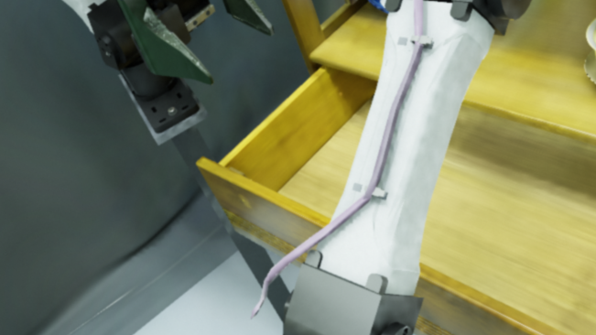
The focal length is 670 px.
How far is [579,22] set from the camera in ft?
2.64

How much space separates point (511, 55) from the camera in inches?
31.56

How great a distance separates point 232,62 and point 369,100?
2.470 feet

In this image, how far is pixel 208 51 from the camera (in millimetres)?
1632

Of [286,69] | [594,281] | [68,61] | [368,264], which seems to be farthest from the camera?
[286,69]

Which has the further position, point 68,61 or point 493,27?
point 68,61

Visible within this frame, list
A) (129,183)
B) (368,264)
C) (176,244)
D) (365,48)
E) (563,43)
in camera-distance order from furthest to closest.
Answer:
(176,244) > (129,183) > (365,48) > (563,43) > (368,264)

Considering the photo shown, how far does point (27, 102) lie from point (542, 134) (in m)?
1.02

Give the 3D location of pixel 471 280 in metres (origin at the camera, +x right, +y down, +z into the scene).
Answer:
(0.194, 0.127, 0.746)

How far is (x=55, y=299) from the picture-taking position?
5.348 ft

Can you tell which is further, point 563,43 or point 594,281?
point 563,43

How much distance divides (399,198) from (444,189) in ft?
1.43

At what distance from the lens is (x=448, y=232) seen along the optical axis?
2.634 ft

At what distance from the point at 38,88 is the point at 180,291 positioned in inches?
22.20

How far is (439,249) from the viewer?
2.591 feet

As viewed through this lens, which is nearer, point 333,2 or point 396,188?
point 396,188

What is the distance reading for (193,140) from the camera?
3.409ft

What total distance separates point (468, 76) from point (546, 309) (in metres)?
0.34

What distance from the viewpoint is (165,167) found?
164.0cm

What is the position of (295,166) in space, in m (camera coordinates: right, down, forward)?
(-0.004, -0.002, 0.958)

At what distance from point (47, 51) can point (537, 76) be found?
3.301 feet

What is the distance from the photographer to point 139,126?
154.9 centimetres

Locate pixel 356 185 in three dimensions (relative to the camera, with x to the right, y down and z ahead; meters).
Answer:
(0.040, 0.012, 0.452)
